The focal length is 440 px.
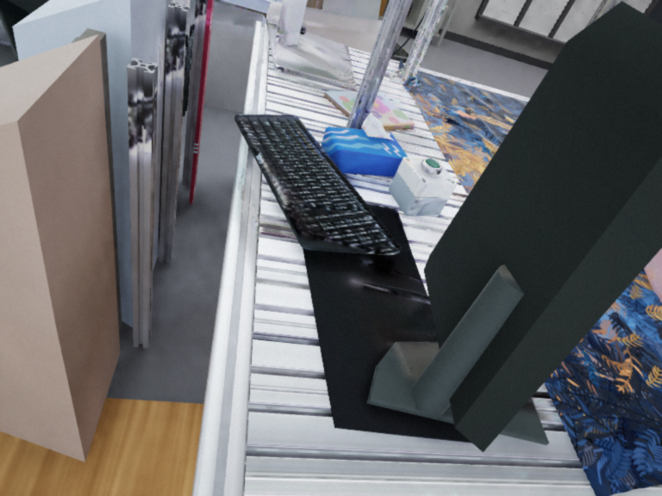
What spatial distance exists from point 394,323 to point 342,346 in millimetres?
81

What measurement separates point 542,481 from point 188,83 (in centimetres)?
103.6

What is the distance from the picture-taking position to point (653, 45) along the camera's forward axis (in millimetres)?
293

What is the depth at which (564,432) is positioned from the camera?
1.617ft

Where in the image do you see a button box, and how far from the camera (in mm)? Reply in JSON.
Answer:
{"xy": [426, 182], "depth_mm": 681}

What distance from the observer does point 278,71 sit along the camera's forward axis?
3.208 feet

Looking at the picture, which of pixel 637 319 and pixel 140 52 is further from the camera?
pixel 140 52

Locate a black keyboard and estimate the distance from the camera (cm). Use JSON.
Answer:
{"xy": [319, 225], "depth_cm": 59.3}

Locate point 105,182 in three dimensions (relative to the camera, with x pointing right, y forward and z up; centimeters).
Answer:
(-40.5, 78.5, 11.7)

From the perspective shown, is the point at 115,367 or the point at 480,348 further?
the point at 115,367

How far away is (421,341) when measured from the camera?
52.6 cm

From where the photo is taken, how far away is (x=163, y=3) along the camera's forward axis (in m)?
0.926

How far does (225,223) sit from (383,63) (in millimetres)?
1086

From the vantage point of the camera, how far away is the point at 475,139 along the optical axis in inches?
40.18

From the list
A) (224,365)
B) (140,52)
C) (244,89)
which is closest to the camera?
(224,365)

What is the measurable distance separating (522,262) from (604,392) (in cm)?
32.4

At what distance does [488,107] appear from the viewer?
121.2 centimetres

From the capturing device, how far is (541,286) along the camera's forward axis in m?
0.333

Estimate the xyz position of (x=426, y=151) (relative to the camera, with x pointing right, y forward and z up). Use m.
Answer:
(0.199, 0.912, 0.201)
